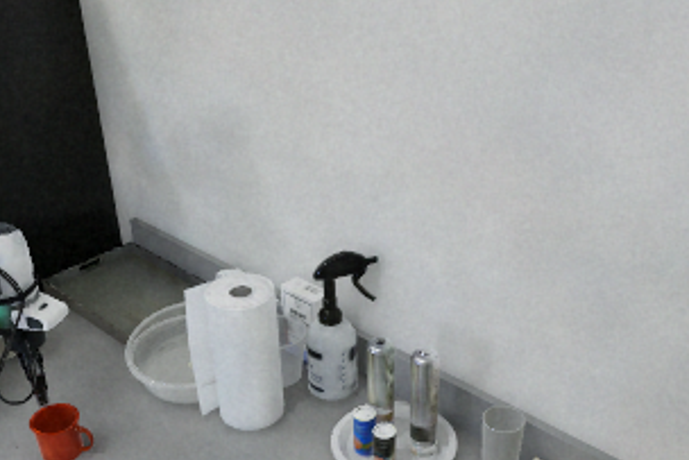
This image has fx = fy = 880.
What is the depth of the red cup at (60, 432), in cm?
158.4
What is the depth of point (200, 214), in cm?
204.0
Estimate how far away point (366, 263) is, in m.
1.627
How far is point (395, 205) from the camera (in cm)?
156.2
